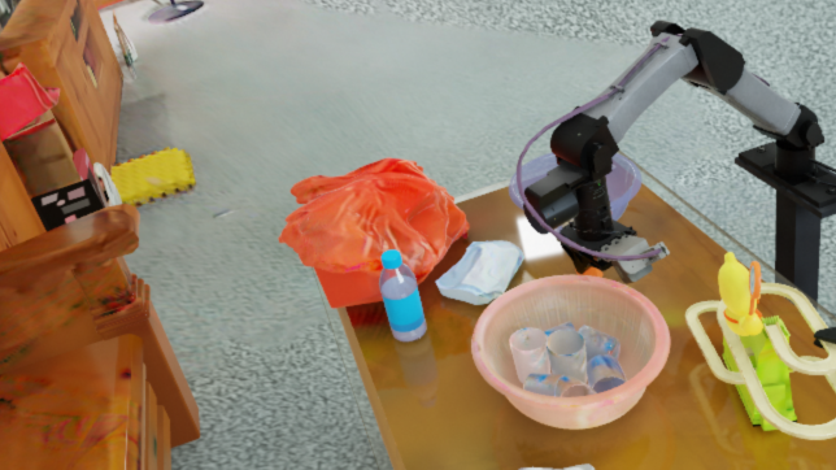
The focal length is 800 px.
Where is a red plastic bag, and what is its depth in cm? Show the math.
Position in the image: (373, 203)
Edge pixels: (314, 268), (427, 178)
Apparent size = √((427 − 314)² + (268 − 178)²) = 144 px
Physical size ≈ 24.2 cm
Depth = focal length × physical size / apparent size = 800 × 24.2 / 144 = 134.4 cm
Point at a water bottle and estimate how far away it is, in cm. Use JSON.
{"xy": [401, 318], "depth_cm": 125.3}
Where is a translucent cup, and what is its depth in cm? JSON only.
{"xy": [522, 349], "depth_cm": 114.9}
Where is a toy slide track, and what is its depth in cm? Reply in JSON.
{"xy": [758, 353], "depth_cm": 95.2}
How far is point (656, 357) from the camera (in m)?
1.00
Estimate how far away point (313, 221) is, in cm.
133.2
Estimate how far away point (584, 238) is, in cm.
121.6
